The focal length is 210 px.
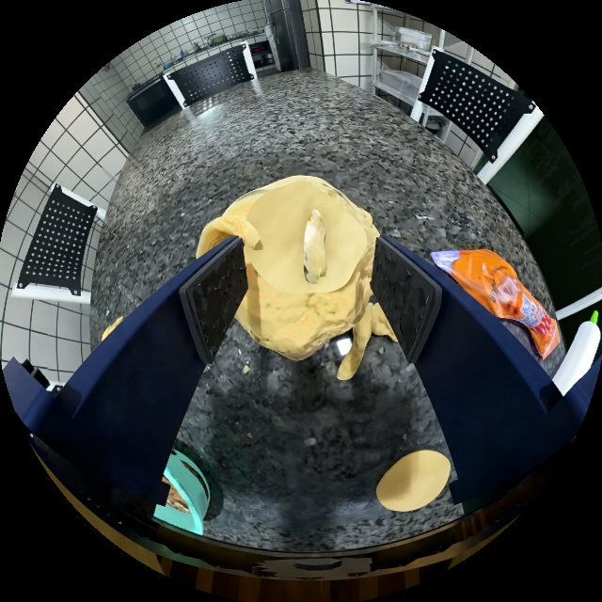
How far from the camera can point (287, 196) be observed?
0.12m

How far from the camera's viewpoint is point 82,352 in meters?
0.84

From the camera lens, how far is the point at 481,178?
0.28 metres

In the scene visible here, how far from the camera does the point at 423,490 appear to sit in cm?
11.8

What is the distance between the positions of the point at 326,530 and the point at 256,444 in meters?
0.13

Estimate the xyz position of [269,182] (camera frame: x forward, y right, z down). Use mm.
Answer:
(237, -40, -151)

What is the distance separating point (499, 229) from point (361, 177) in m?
0.20

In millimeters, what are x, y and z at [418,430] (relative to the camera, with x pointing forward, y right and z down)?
(142, 104, 114)

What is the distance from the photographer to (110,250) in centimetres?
26.3

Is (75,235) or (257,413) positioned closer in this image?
(257,413)

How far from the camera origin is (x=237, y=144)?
0.913 feet

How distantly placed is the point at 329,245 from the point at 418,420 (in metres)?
0.17

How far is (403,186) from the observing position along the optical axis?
210 mm

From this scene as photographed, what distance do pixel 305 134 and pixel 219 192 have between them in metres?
0.17

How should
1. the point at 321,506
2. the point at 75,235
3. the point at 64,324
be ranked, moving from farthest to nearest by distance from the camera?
the point at 64,324
the point at 75,235
the point at 321,506

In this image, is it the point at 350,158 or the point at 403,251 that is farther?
the point at 350,158

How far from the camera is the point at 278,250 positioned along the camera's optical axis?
0.13 meters
